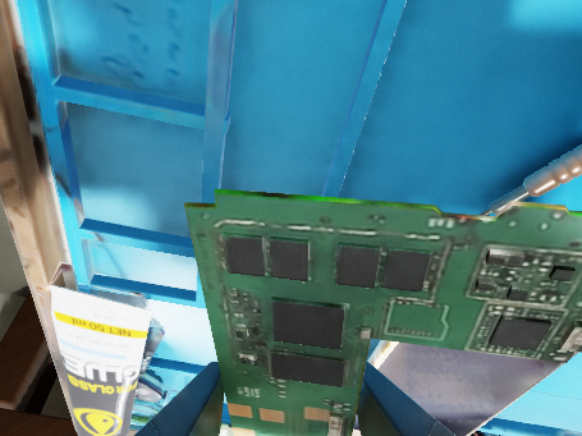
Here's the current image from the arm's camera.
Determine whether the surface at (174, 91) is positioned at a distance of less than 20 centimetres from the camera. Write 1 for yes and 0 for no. 1
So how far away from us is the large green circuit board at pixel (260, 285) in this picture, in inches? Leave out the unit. 4
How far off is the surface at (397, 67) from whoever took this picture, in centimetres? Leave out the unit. 13
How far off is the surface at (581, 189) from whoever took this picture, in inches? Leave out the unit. 6
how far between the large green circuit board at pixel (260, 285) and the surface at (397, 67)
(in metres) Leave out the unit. 0.07
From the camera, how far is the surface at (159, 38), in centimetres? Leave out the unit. 12
